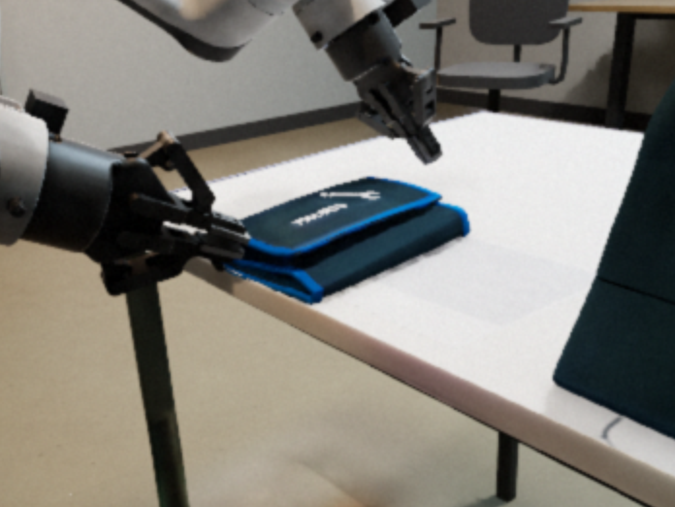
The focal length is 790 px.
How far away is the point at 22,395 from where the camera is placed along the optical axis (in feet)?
6.442

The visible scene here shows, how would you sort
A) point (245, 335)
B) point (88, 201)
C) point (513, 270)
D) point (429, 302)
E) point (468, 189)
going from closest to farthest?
point (88, 201) → point (429, 302) → point (513, 270) → point (468, 189) → point (245, 335)

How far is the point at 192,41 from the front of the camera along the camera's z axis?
0.823 meters

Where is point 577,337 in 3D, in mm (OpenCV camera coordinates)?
(156, 55, 544)

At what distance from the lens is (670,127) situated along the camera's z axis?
0.473 m

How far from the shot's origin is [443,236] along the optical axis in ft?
2.661

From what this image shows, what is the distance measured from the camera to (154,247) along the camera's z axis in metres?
0.558

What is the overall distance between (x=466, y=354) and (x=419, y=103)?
1.162ft

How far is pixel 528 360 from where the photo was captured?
59.9 cm

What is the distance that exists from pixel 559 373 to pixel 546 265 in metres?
0.234

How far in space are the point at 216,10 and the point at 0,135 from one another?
386mm

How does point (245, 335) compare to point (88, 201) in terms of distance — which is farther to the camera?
point (245, 335)

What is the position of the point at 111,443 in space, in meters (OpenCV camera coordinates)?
(-0.522, 0.441, 1.765)

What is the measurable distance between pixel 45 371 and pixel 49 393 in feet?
0.407

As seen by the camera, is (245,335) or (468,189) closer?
(468,189)

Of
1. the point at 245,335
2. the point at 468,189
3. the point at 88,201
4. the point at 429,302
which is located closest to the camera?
the point at 88,201

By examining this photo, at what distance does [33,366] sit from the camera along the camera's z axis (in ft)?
6.925

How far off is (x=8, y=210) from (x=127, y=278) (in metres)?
0.118

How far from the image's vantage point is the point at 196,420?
1.862 metres

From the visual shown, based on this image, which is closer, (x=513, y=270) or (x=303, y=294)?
(x=303, y=294)

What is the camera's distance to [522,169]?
1098 millimetres

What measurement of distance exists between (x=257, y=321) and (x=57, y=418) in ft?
2.324

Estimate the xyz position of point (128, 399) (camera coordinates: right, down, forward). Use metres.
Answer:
(-0.530, 0.371, 1.951)
